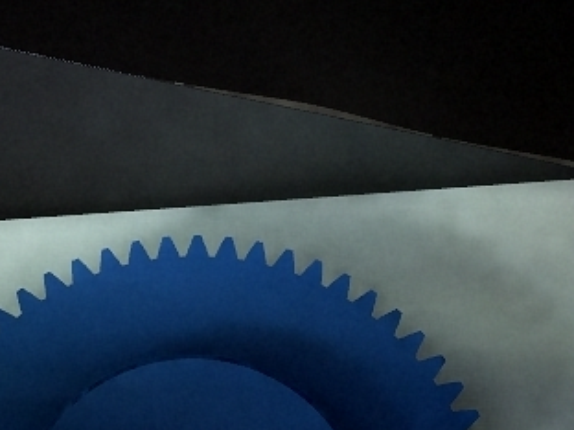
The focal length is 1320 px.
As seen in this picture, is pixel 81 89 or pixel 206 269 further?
pixel 81 89

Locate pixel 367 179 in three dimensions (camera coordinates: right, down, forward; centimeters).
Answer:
(1.0, -0.5, 17.3)

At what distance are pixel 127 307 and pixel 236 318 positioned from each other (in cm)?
1.1

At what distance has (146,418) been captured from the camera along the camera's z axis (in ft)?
0.397

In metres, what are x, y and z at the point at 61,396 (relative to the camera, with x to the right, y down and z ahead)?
(-0.023, 0.018, 0.132)

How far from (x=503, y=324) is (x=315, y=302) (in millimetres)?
35

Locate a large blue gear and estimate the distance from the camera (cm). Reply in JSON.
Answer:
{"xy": [164, 416], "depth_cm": 12.1}

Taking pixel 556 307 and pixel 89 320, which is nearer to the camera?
pixel 89 320

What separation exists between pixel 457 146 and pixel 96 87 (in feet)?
0.159

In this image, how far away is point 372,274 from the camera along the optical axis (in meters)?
0.163

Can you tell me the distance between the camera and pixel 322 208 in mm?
165

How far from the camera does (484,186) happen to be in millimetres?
167

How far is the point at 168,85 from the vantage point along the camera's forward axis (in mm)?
176

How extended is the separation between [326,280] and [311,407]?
4.2 cm

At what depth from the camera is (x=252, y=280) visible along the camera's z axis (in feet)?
0.446

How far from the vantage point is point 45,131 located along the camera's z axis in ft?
0.568

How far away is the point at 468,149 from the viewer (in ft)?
0.573
